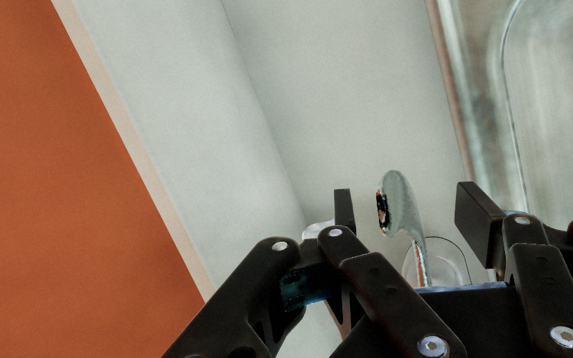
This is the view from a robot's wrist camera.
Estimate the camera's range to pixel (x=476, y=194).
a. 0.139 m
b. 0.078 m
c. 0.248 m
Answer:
a. 0.139 m
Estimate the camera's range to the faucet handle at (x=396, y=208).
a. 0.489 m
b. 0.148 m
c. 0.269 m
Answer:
b. 0.148 m
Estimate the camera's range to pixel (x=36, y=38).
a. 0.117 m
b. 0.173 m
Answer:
b. 0.173 m
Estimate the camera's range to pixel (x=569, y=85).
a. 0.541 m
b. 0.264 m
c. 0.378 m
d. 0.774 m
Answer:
b. 0.264 m
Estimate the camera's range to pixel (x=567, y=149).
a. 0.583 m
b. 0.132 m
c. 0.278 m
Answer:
c. 0.278 m
